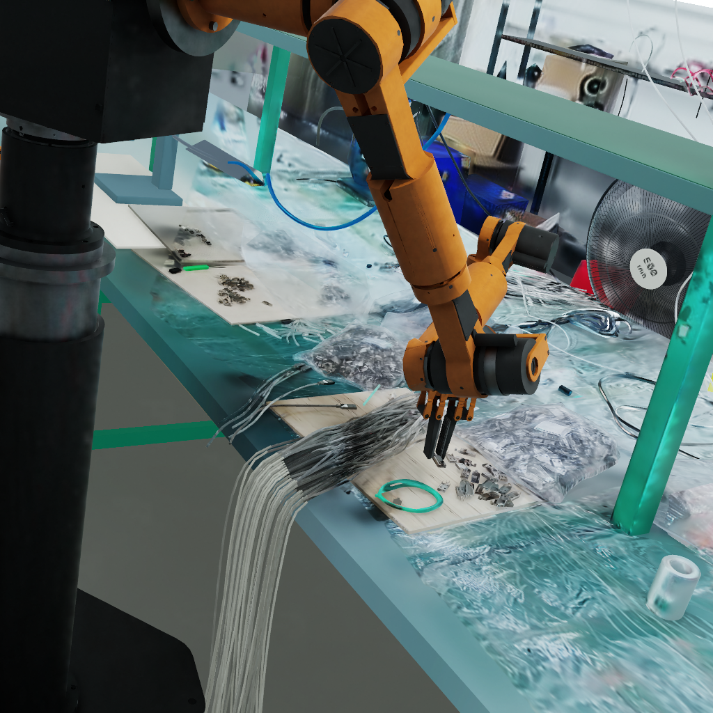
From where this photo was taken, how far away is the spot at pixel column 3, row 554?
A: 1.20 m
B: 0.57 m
A
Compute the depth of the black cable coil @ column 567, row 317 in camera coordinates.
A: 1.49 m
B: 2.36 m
B
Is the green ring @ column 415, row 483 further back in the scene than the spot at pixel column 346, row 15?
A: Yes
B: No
A
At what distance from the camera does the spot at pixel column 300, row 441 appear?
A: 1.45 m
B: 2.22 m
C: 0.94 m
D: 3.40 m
A
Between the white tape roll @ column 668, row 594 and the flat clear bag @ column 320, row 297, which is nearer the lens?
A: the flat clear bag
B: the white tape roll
B
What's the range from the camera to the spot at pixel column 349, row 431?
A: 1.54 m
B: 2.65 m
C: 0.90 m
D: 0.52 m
A
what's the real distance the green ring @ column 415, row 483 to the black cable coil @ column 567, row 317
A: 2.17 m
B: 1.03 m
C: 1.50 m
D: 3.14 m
B
